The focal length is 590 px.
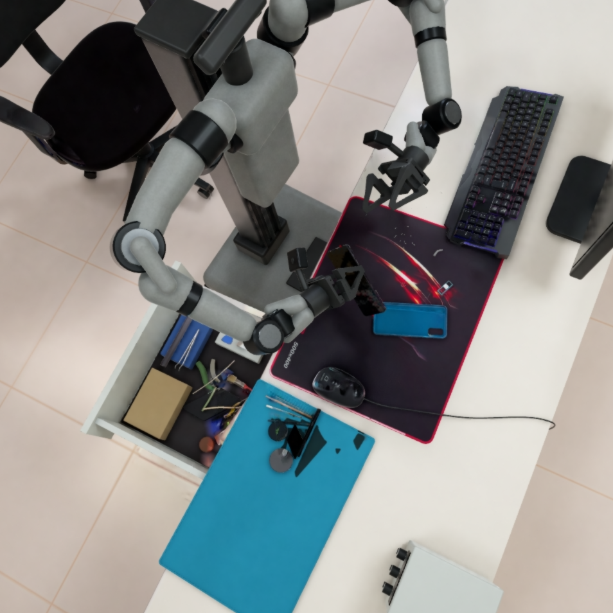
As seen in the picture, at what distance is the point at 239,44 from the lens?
1062 mm

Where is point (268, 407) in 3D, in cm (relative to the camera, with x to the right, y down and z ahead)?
(-8.5, 22.8, 133.8)

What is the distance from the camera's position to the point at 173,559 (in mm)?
1264

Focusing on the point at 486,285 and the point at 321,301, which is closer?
the point at 321,301

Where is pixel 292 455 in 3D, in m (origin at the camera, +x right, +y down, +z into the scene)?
(-0.031, 0.329, 1.305)

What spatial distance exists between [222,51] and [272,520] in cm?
93.7

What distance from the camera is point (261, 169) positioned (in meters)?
1.35

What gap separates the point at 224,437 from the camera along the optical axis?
1435 mm

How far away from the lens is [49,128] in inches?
68.05

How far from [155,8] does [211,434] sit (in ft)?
3.18

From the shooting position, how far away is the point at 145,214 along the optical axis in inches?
39.18

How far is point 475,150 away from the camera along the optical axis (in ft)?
4.84

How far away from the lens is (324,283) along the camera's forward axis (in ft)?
3.81

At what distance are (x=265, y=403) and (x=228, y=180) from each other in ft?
2.02

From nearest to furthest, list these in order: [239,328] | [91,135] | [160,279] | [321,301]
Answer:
[160,279], [239,328], [321,301], [91,135]

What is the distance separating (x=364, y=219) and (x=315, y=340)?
1.075 ft

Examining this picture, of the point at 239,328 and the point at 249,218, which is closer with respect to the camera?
the point at 239,328
